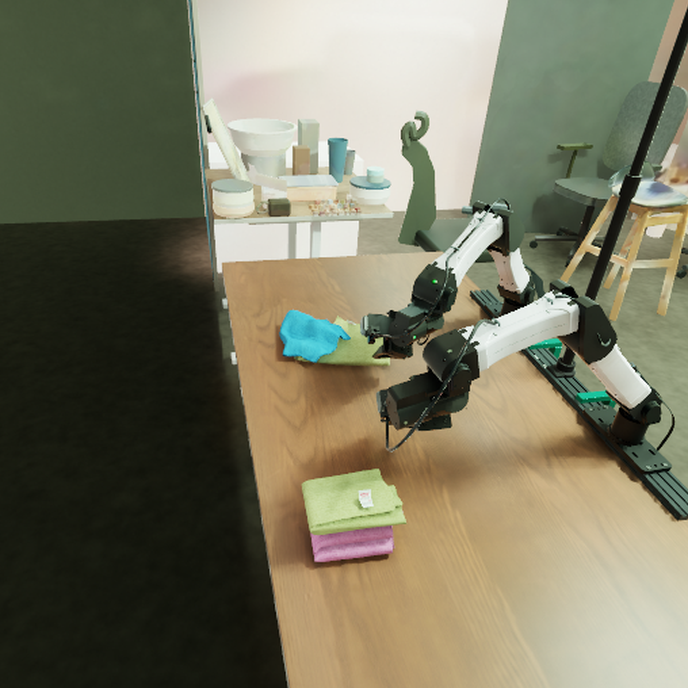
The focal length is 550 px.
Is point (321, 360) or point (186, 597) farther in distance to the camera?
point (186, 597)

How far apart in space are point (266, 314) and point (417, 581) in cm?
90.9

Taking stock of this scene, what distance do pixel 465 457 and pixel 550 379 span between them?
0.38 metres

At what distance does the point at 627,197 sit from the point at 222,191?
4.898ft

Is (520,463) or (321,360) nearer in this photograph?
(520,463)

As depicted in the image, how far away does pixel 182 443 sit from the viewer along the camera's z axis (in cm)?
215.7

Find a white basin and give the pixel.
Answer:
(268, 130)

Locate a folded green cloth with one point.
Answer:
(371,497)

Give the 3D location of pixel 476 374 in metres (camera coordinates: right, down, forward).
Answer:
(0.206, 0.048, 0.869)

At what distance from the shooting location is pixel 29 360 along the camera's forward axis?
8.432 ft

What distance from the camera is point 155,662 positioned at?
56.21 inches

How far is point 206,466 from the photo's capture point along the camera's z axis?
2058mm

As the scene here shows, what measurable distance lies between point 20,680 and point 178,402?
1.19m

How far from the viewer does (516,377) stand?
1376mm

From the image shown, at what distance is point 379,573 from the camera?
0.87m

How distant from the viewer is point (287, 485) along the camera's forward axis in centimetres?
102.0

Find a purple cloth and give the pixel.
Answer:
(341, 550)

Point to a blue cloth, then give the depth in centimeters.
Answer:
(321, 340), 141.9 centimeters

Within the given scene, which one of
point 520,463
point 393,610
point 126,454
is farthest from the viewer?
point 126,454

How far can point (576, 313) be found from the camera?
87.6 cm

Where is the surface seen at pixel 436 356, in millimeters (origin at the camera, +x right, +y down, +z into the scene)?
(144, 21, 861)
